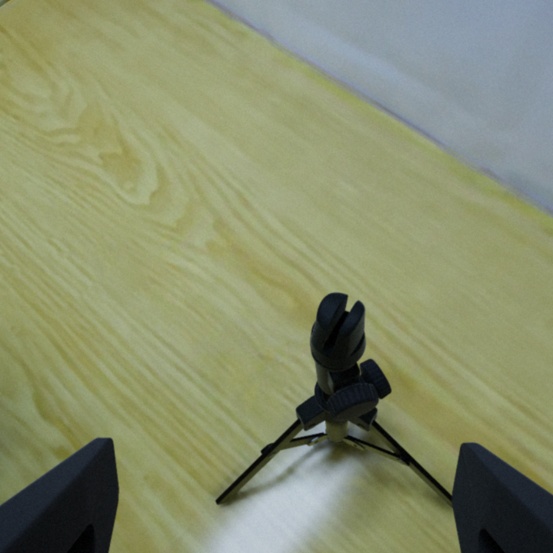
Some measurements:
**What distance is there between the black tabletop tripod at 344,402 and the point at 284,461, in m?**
0.162 metres

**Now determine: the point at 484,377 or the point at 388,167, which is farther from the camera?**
The point at 388,167

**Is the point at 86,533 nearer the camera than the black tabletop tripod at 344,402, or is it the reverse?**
The point at 86,533

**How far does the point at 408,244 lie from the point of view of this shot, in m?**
0.478 metres

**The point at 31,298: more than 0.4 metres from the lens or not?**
Yep

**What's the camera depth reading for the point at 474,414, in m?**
0.413 metres

